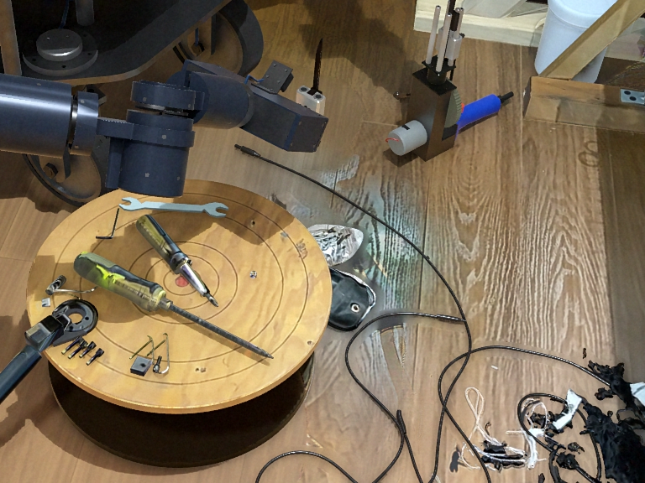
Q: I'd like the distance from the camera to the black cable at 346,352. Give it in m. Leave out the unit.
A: 1.44
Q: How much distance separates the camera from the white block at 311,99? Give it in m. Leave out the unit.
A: 1.37
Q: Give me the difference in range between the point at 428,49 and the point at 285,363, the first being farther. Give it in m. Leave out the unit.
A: 0.36
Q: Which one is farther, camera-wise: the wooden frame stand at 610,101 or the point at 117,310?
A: wooden frame stand at 610,101
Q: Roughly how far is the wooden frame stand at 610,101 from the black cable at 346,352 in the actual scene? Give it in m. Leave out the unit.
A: 0.66
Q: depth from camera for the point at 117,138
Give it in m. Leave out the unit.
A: 1.08
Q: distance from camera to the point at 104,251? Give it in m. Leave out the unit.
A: 1.33
